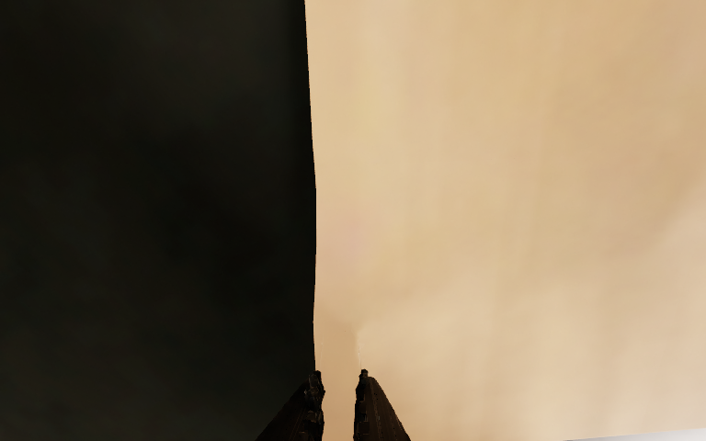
In this image, which is closer: pixel x=537, y=418 or pixel x=408, y=232?
pixel x=408, y=232
Kindly provide the distance between pixel x=654, y=71 and pixel x=447, y=375.
around 7.9 centimetres
I need to know: is pixel x=564, y=141 over 19 centimetres from the camera? True or false?
false
the depth at pixel x=447, y=375?
around 9.8 centimetres
Looking at this photo, what's the depth of pixel x=654, y=71?
around 7.3 centimetres
Let me know the depth of pixel x=417, y=263.
around 8.7 centimetres
For this image, is pixel x=407, y=20 less than 10 centimetres away from the camera? True or false?
true
